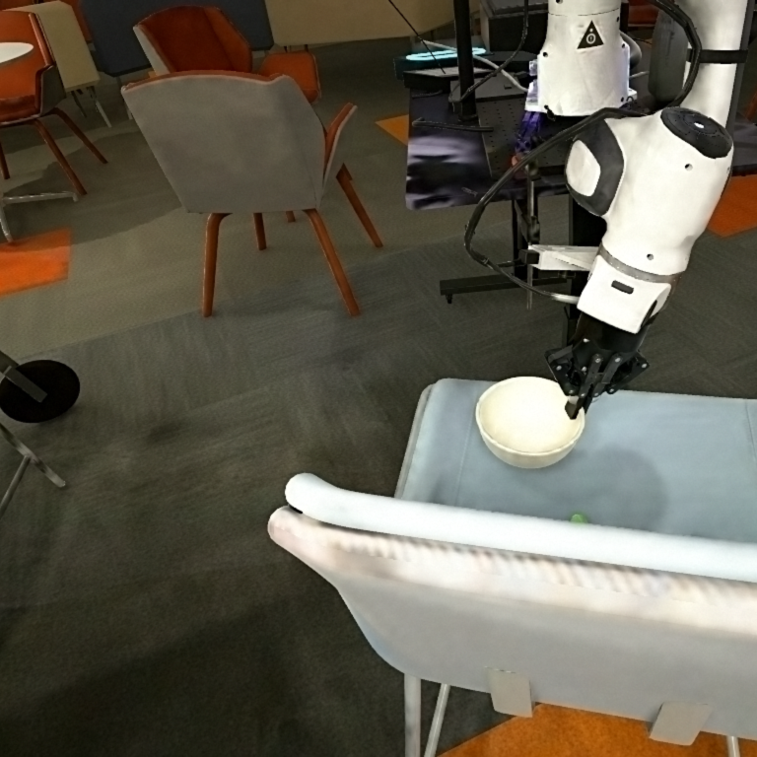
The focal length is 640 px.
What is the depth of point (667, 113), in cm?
56.6
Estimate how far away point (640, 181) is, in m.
0.581
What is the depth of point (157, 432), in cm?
186.7
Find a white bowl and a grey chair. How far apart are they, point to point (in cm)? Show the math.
White bowl: at (542, 431), depth ≈ 81.7 cm
Grey chair: at (251, 143), depth ≈ 187.9 cm
Difference across the image ≈ 103.4 cm
Depth difference = 187.9 - 81.7 = 106.2 cm
Total distance = √(difference across the image² + depth difference²) = √(103.4² + 106.2²) = 148.2 cm
